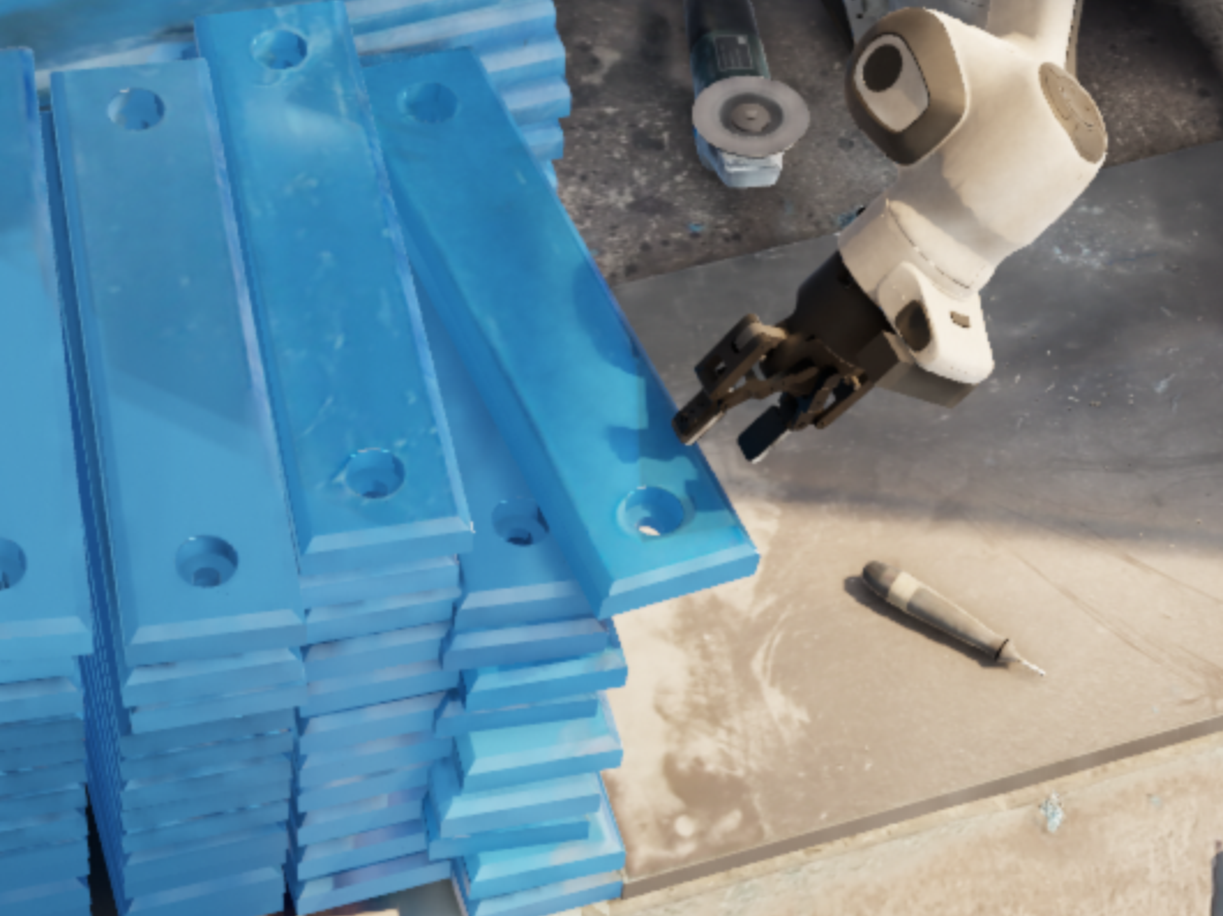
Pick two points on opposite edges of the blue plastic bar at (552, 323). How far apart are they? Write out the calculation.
Real size ≈ 11.6 cm
Edge pixels: (467, 368), (611, 293)
Size in pixels = √((611 - 467)² + (368 - 293)²) = 162 px
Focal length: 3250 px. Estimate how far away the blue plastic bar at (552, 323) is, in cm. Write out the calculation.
Depth = focal length × real size / size in pixels = 3250 × 11.6 / 162 = 232.7 cm
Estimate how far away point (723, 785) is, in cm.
233.4
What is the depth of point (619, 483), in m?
2.15
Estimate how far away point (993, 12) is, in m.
2.21
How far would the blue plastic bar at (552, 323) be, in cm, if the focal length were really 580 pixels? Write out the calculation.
Depth = focal length × real size / size in pixels = 580 × 11.6 / 162 = 41.5 cm
